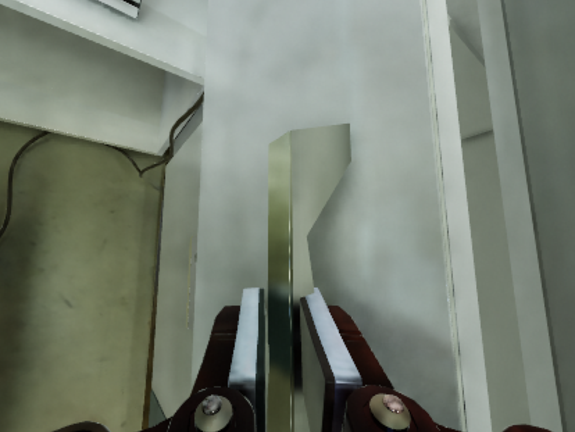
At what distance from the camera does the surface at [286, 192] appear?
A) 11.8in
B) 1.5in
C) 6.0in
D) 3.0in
D)
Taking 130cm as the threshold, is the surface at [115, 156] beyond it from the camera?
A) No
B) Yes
A)
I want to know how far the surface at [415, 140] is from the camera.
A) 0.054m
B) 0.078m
B)
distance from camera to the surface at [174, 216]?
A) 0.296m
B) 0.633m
B)
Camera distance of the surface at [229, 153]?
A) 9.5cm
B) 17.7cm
B)
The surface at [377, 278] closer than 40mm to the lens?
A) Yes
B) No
B)
